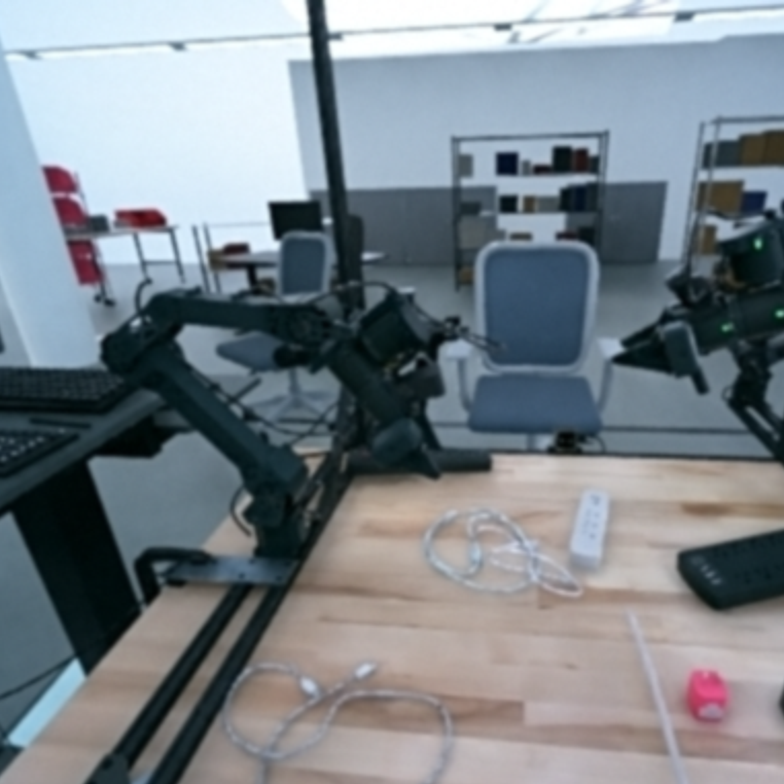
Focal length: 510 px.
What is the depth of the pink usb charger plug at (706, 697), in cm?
55.9
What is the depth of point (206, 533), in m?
2.10
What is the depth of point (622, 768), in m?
0.50
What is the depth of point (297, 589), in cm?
73.3
